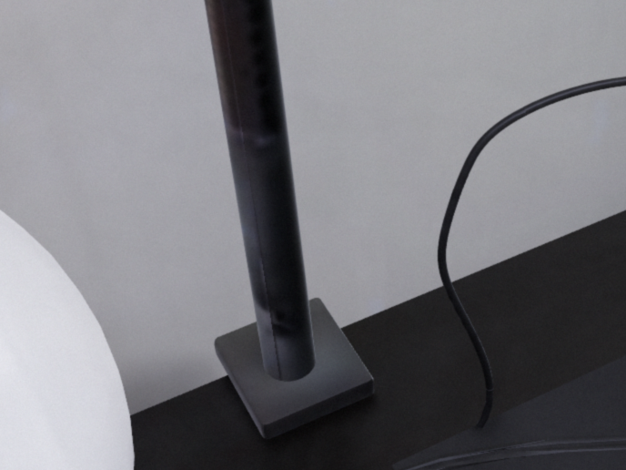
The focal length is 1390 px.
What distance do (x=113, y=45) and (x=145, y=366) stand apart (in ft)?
1.307

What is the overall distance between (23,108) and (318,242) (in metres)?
0.380

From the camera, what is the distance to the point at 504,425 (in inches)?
27.66

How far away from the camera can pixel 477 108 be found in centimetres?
140.4

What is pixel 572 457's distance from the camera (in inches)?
26.99

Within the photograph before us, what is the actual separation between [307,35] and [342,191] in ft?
0.668

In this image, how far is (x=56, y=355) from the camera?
0.232m

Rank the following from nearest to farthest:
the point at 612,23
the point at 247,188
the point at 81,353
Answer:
the point at 81,353, the point at 247,188, the point at 612,23

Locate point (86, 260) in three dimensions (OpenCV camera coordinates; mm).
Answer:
(-212, 23, 1301)

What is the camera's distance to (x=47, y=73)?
1.150 metres

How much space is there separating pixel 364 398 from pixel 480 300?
0.092 m

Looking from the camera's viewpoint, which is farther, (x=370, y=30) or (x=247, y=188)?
(x=370, y=30)

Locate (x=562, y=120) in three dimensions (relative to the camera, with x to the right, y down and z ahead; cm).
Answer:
(26.5, -12.1, 147.3)

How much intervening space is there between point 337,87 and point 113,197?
0.233m

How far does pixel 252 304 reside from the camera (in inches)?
56.76

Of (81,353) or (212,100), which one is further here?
(212,100)

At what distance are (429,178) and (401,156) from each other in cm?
5.3

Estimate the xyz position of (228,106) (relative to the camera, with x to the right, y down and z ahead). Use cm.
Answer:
(-3.6, -5.5, 59.3)

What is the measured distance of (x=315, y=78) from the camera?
50.51 inches

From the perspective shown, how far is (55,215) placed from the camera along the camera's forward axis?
49.23 inches

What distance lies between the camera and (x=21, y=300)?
23.2 centimetres

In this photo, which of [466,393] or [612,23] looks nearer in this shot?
[466,393]

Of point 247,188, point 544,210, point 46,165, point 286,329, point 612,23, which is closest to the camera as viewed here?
point 247,188
